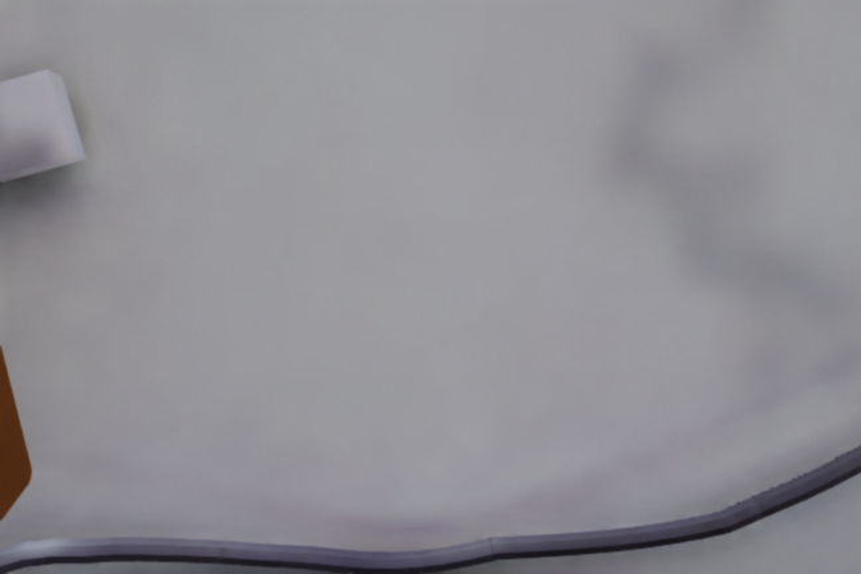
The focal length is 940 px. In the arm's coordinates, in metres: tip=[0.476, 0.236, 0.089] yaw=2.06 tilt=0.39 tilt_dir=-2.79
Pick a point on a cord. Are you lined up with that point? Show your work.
Cord: at (323, 560)
Going straight down, the gripper lands at: (484, 327)
Error right in the picture ≈ -0.022 m
Error up in the picture ≈ -0.031 m
Picture right, in the arm's axes = (cos(yaw), sin(yaw)) = (cos(2.06), sin(2.06)) = (-0.470, 0.883)
Picture up, in the arm's axes = (-sin(yaw), cos(yaw)) = (-0.883, -0.470)
Move = error right × picture right + error up × picture up = -0.022 × (-0.470, 0.883) + (-0.031) × (-0.883, -0.470) = (0.038, -0.005) m
Target = tip + move = (0.476, 0.236) + (0.038, -0.005) = (0.514, 0.231) m
Distance to move = √(0.038² + (-0.005)²) = 0.038 m
Lined up (within 0.02 m)? 0.038 ≥ 0.02, so no
